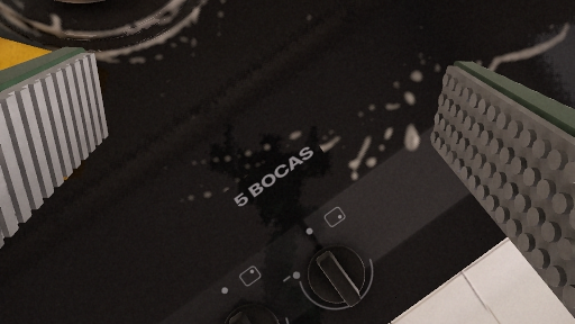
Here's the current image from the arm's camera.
The gripper tips — how far from the burner knob located at x=341, y=282? Round it.
0.18 m.

Before grasping the spot at x=143, y=119, what lateral and vertical alignment move is needed? Round it.
0.09 m left / 0.07 m down.

Do I correct left or right to get aligned with the spot at x=336, y=126?
Right.

In gripper coordinates, how is the spot at x=19, y=246 offset from the fingertips? Round it.
0.18 m left / 0.14 m down / 0.11 m forward.

